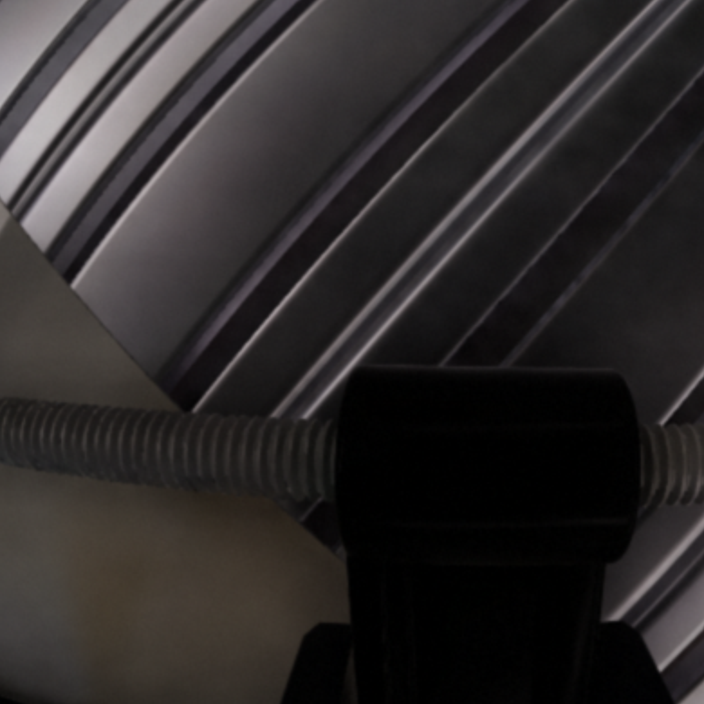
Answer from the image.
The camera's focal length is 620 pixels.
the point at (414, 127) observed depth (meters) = 0.122
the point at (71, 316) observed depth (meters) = 0.126
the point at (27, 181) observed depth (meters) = 0.129
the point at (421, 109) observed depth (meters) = 0.122
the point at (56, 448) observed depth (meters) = 0.092
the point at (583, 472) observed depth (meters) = 0.069
